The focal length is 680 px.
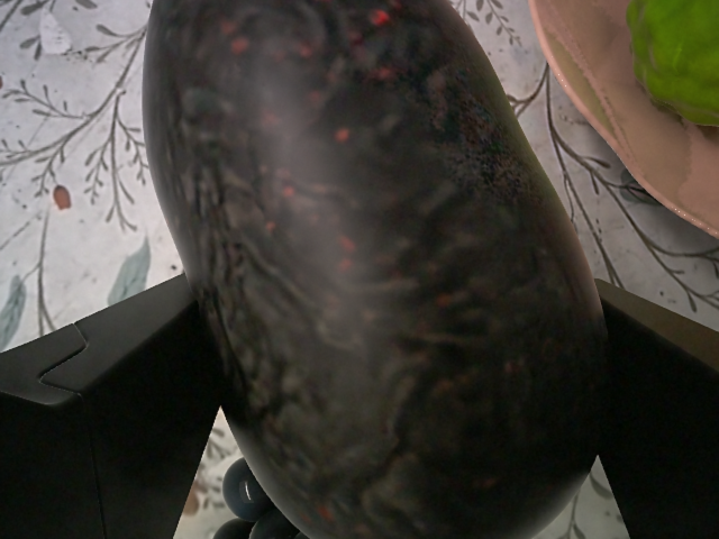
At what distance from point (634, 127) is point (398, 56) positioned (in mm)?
172

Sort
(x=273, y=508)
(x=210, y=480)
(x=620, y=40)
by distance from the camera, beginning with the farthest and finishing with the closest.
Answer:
(x=620, y=40)
(x=210, y=480)
(x=273, y=508)

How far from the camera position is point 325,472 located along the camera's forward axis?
7.7cm

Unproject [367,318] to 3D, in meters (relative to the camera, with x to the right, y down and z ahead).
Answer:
(0.001, 0.005, 0.071)

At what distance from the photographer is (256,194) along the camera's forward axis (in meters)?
0.073

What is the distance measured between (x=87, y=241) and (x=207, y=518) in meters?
0.100

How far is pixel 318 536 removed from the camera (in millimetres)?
85

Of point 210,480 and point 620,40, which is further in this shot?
point 620,40

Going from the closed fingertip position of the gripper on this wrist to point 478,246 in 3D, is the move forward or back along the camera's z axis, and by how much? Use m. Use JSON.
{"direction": "back", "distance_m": 0.040}

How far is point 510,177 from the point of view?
7.7 cm

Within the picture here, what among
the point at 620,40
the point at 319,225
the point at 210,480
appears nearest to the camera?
the point at 319,225

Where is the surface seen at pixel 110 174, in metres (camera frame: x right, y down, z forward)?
(-0.084, -0.032, 0.230)

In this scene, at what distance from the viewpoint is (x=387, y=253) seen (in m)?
0.071

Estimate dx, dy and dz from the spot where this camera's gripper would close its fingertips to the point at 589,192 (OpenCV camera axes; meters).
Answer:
(0.081, -0.034, 0.145)

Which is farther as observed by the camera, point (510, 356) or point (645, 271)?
point (645, 271)

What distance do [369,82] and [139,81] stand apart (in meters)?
0.187

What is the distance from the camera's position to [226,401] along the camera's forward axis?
86 millimetres

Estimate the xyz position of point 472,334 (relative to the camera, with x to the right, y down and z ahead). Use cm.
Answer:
(1.2, 0.7, 7.2)

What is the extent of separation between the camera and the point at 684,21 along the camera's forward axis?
0.205m

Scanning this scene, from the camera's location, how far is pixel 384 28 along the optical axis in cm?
7.3

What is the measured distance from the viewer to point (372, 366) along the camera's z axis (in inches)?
2.82

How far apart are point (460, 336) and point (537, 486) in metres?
0.022

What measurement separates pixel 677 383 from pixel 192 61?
0.066m

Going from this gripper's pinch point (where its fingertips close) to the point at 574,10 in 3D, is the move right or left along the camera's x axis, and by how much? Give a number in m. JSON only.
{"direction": "right", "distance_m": 0.066}

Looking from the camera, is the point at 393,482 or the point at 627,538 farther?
the point at 627,538

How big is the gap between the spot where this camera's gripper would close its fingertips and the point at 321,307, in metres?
0.041

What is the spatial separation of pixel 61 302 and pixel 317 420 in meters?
0.175
